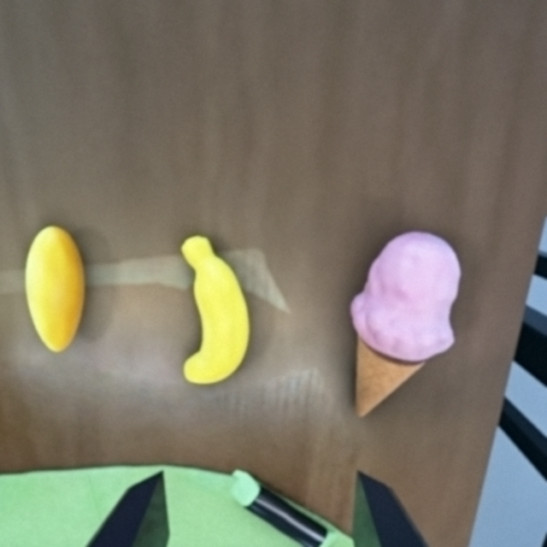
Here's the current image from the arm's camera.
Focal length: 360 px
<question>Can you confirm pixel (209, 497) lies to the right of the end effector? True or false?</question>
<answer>False</answer>
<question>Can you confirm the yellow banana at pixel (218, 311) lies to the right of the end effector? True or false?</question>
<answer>False</answer>
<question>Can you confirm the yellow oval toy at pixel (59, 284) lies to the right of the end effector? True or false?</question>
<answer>False</answer>
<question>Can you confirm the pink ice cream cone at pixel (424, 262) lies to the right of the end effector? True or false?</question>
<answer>True</answer>
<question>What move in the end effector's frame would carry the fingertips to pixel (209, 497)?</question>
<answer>Left: 3.3 centimeters / down: 8.8 centimeters / forward: 8.3 centimeters</answer>
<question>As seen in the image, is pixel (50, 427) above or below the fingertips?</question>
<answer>Above</answer>
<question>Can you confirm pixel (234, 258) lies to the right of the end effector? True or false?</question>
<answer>False</answer>
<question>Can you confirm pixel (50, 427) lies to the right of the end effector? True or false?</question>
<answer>False</answer>
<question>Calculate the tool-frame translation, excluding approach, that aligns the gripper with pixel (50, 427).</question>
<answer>Left: 11.9 centimeters / down: 4.2 centimeters</answer>
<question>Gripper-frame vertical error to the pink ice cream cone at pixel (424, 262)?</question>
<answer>Up: 6.1 centimeters</answer>
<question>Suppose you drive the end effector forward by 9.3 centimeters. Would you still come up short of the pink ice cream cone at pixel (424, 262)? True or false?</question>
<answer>False</answer>
